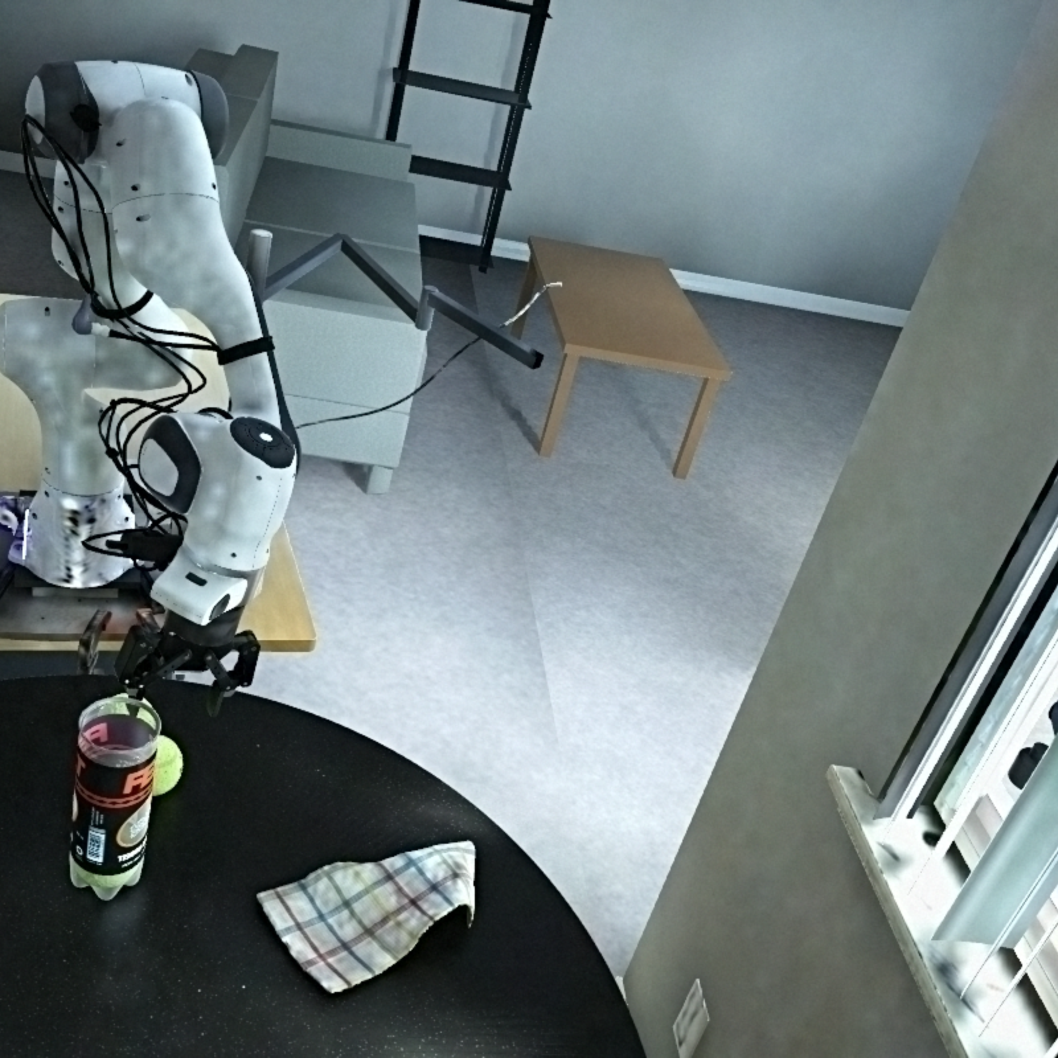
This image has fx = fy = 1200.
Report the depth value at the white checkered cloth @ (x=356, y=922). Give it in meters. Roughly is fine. 1.2m
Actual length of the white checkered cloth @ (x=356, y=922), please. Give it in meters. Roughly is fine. 0.2m
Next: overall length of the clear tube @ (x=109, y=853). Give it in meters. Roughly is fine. 0.2m
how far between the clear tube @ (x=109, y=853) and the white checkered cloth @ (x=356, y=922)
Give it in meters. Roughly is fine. 0.3m
